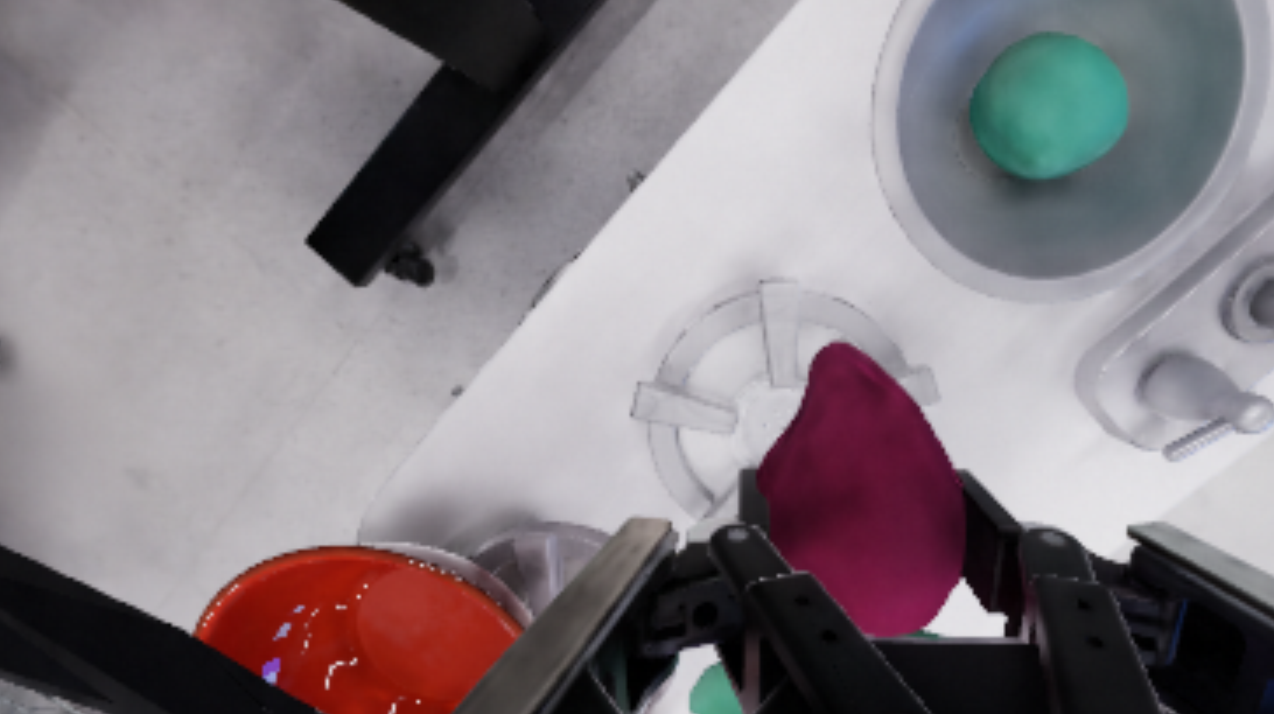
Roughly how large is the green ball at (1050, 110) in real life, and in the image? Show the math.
Actual size ≈ 6.4 cm
Endpoints: (1016, 42), (1080, 171)
Apparent size = √((1080 − 1016)² + (171 − 42)²) = 144 px
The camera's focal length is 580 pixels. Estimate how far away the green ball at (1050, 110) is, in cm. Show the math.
Depth = focal length × actual size ÷ apparent size = 580 × 6.4 ÷ 144 = 25.8 cm
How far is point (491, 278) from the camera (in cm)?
70.0
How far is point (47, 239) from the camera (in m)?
0.700
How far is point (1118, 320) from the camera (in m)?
0.271
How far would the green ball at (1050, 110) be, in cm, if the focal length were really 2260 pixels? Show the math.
Depth = focal length × actual size ÷ apparent size = 2260 × 6.4 ÷ 144 = 100.4 cm
